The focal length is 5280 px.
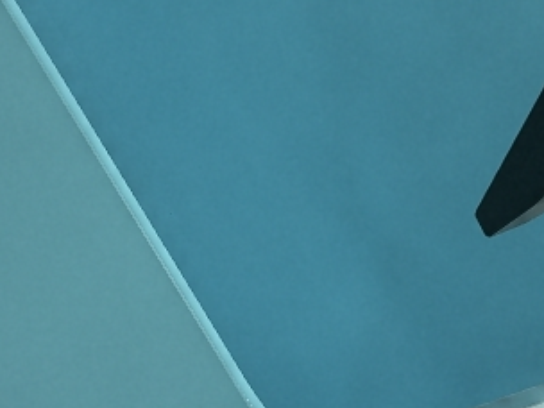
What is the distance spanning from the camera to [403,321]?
2.840 ft

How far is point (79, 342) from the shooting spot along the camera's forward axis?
636mm

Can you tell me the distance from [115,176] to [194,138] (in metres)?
0.243

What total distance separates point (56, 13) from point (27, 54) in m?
0.248

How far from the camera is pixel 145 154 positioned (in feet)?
2.879

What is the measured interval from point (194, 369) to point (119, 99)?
9.92 inches

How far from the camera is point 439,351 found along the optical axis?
86.4 centimetres

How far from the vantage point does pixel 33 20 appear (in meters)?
0.883

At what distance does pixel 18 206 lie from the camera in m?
0.637

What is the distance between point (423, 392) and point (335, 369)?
0.015 m

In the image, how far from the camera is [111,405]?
635 millimetres

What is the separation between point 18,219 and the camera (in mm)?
637

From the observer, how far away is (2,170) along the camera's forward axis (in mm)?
637

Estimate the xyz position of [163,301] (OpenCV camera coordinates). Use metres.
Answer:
(-0.013, 0.012, 0.630)

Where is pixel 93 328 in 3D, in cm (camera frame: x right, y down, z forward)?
(-2.1, 1.5, 63.5)

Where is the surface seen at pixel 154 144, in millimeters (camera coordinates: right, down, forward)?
(-19, -10, 877)
